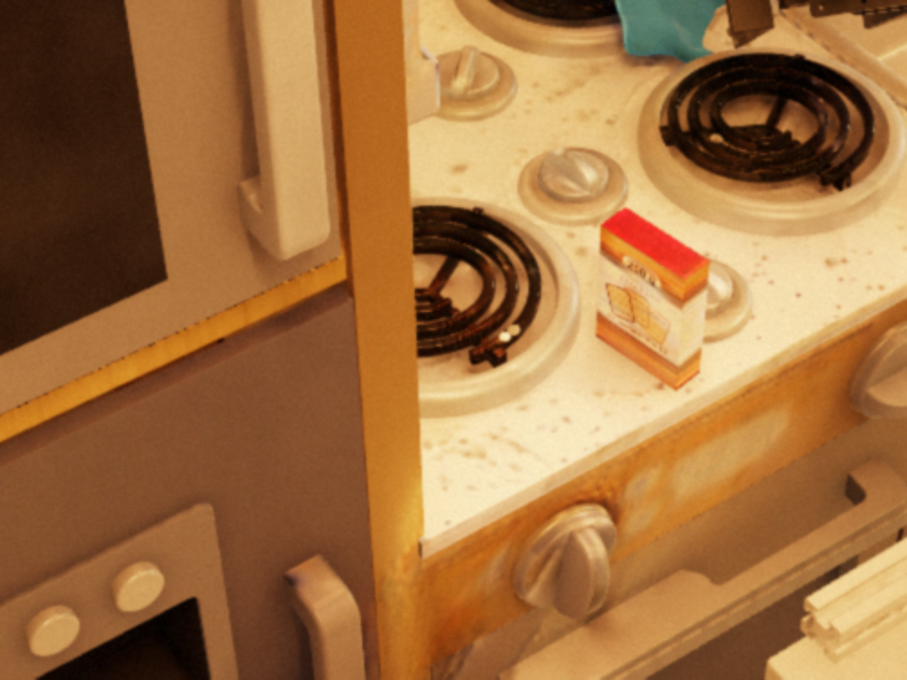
<question>How wide does the panel knob located at [563, 576] measure in millimetres?</question>
<answer>approx. 36 mm</answer>
<question>how wide the stove knob located at [561, 181] is in millimetres?</question>
<answer>approx. 35 mm</answer>
<question>Say how far the stove knob located at [561, 181] is from the panel knob located at [563, 576]. Report lengths in millimetres.</question>
<answer>approx. 197 mm</answer>
